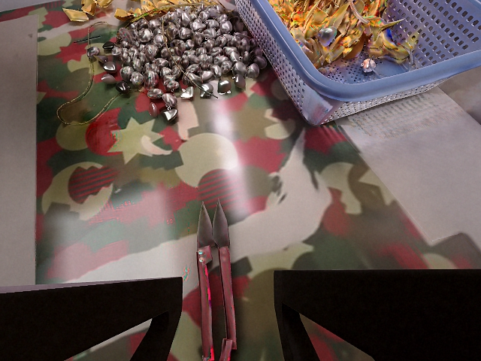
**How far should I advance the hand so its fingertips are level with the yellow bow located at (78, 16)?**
14.6 cm

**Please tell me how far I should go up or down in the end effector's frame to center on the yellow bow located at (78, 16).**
Up: 27.4 cm

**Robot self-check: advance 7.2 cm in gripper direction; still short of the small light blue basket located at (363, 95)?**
No

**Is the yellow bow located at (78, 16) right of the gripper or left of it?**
Left

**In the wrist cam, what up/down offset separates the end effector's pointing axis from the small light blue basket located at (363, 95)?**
Up: 10.4 cm

